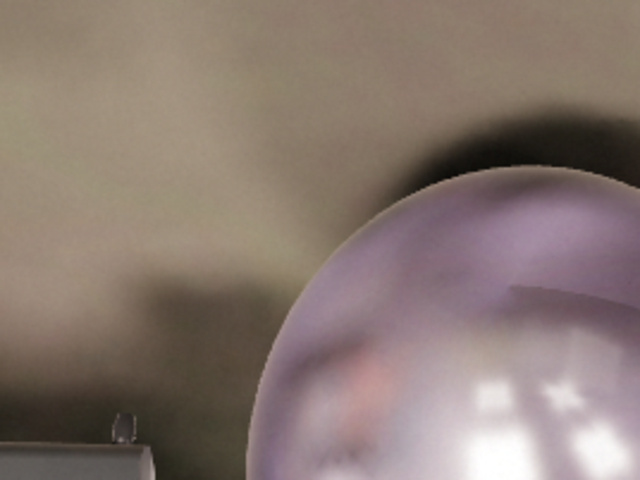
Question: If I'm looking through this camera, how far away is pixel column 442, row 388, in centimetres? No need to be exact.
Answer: 10cm.

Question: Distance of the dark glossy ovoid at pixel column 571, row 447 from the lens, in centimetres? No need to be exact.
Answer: 10cm.

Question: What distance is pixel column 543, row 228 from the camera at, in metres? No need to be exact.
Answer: 0.11m.

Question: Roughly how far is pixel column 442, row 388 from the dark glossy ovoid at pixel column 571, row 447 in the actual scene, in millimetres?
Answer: 8mm.

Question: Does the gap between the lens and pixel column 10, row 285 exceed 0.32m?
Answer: Nope.

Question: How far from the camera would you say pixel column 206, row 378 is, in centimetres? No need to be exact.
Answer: 16cm.

